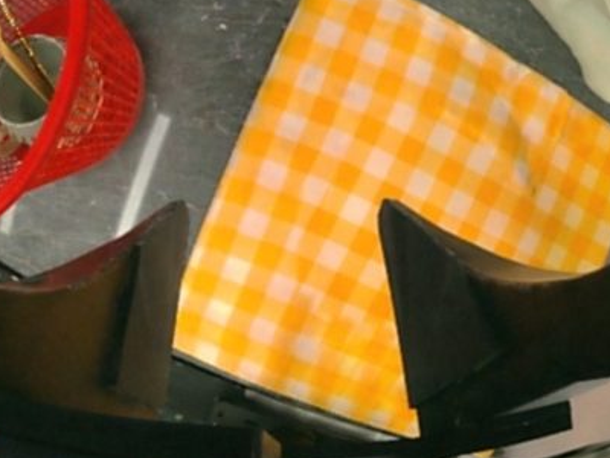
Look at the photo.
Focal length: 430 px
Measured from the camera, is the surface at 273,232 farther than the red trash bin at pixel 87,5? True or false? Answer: true
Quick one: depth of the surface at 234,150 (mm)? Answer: 418
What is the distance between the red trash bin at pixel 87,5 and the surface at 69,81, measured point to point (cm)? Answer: 4
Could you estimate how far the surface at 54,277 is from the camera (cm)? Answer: 8
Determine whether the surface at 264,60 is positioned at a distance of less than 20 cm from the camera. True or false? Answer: false
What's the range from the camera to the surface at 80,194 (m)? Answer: 0.42
